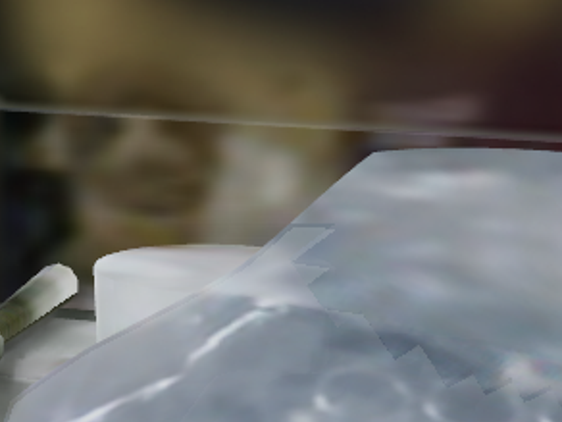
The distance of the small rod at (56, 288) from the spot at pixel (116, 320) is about 0.043 m.
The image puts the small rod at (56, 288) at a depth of 0.566 m.
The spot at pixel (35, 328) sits 0.560 m from the camera.
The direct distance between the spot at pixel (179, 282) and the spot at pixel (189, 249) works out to 0.031 m.
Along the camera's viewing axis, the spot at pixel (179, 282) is 0.524 m out.
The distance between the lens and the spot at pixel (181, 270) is 0.533 m.
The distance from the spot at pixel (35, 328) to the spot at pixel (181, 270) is 0.042 m.
